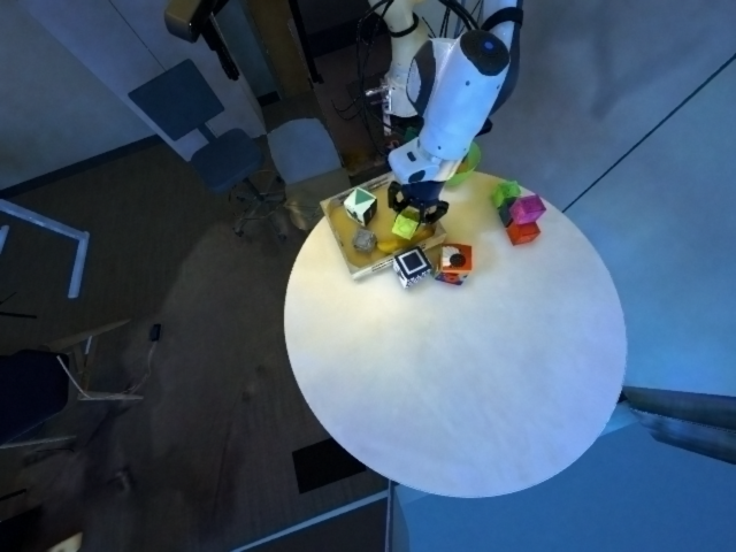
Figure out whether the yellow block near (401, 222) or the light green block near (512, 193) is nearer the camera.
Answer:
The yellow block
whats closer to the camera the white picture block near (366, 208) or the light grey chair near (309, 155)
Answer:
The white picture block
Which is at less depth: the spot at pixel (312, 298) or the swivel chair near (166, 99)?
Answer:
The spot at pixel (312, 298)
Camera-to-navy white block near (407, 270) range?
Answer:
0.618 m
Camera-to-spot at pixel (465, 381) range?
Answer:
0.589 m
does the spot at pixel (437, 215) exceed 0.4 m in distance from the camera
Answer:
Yes
